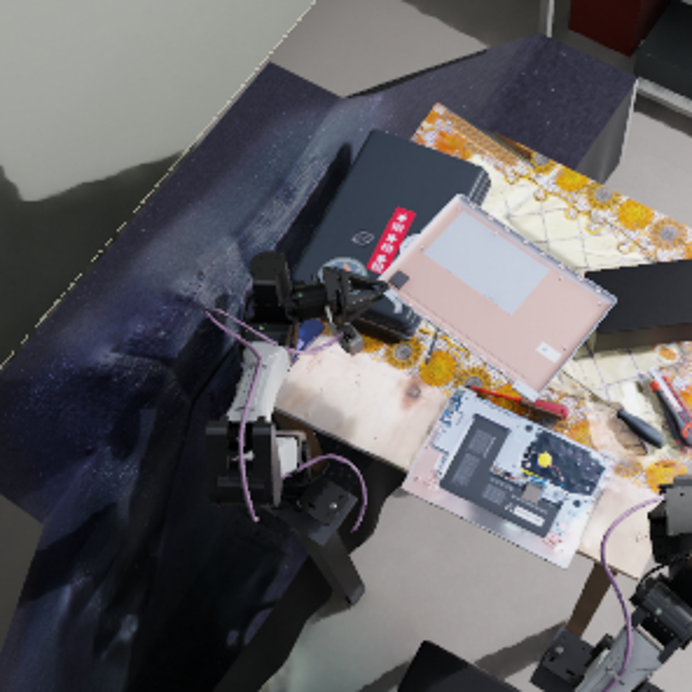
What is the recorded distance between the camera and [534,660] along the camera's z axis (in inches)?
98.69

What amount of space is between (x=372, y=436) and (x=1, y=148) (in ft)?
4.430

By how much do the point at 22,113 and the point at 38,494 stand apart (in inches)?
48.72

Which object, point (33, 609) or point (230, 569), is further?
point (230, 569)

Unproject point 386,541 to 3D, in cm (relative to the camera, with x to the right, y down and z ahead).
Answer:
(10.9, 51.5, 268.1)

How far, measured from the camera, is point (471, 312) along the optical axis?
63.84 inches

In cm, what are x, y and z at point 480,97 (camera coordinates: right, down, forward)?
(35.2, -65.0, 266.7)

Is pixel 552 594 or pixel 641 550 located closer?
pixel 641 550

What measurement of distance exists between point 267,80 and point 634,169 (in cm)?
144.3

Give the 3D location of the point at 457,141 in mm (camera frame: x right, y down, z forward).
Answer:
(229, -420, 2099)

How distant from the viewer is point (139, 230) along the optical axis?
194.2 centimetres

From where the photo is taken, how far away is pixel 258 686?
99.49 inches

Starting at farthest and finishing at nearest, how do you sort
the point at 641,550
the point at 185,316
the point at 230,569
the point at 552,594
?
the point at 552,594
the point at 230,569
the point at 185,316
the point at 641,550

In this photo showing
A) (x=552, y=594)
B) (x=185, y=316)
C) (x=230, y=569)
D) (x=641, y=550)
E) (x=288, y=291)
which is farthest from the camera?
(x=552, y=594)

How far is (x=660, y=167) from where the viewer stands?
3059mm

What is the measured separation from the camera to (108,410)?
1.789m

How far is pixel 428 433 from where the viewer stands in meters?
1.841

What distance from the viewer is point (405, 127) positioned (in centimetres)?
234.4

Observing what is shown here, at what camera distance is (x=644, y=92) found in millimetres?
3057

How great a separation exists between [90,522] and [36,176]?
127.1 centimetres

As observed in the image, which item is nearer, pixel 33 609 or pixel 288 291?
pixel 288 291

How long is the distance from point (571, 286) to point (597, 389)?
0.286m

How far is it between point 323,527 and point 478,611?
37.67 inches
